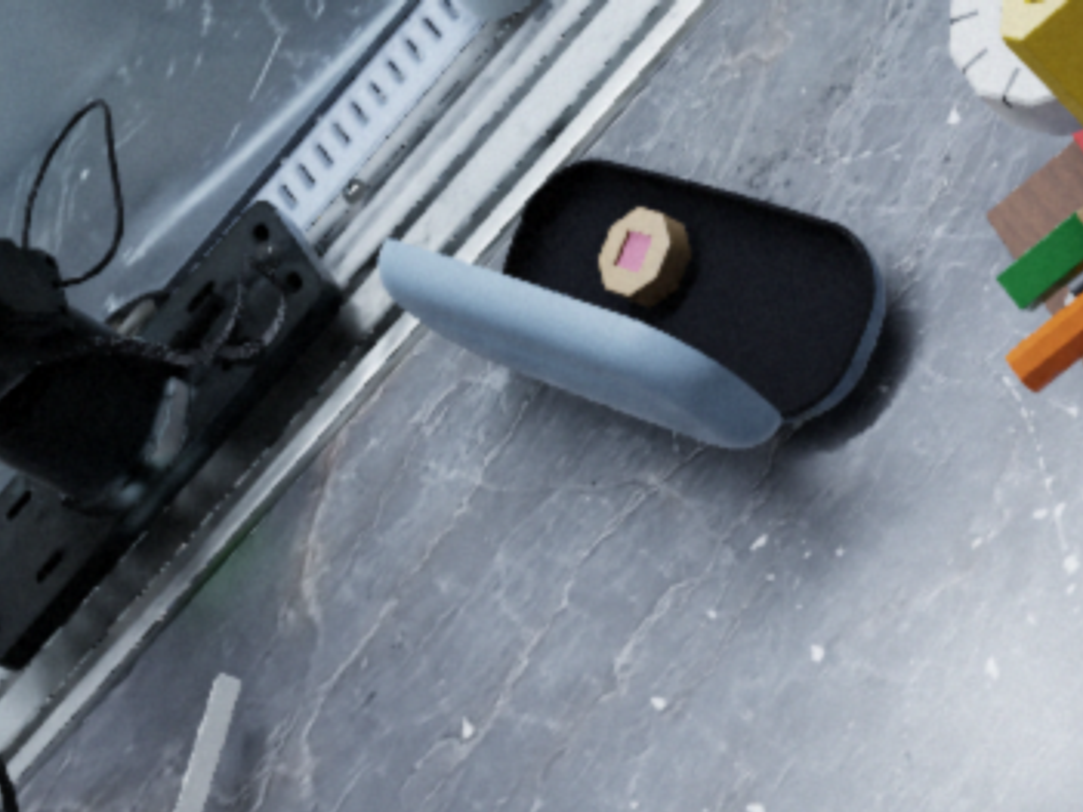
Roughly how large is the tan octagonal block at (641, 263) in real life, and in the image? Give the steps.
Actual size ≈ 3.1 cm
Opposite edges: (628, 299), (662, 213)
Size in pixels = √((662 - 628)² + (299 - 213)²) = 92 px
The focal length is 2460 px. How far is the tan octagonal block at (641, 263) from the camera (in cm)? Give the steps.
Depth = focal length · actual size / size in pixels = 2460 · 3.1 / 92 = 82.9 cm
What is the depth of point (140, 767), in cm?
91.6
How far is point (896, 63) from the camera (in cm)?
81.0
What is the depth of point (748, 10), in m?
0.862
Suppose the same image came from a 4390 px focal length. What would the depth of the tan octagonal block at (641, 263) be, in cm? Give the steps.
Depth = focal length · actual size / size in pixels = 4390 · 3.1 / 92 = 147.9 cm
